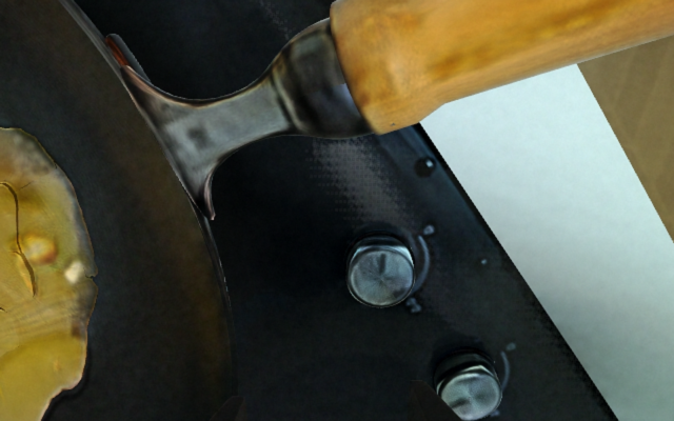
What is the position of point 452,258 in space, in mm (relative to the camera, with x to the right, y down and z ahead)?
(71, 30, 314)

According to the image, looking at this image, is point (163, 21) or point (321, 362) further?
point (321, 362)

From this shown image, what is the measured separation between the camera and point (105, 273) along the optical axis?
0.249m

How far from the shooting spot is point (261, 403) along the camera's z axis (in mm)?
355

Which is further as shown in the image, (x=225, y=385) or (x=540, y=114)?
(x=540, y=114)

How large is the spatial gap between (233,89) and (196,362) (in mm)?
150

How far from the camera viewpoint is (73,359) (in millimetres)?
261

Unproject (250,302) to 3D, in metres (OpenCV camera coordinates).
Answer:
(-0.056, 0.059, 0.329)

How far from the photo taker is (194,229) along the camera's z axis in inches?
7.12

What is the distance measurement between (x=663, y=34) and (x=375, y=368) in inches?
11.27

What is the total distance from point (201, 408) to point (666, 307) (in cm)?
29.0

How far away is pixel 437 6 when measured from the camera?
9.7cm

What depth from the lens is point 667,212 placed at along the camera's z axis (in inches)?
44.58

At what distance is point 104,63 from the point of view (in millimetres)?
162

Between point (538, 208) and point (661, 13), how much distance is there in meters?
0.229

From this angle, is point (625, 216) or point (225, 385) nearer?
point (225, 385)

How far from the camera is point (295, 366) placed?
1.129 feet
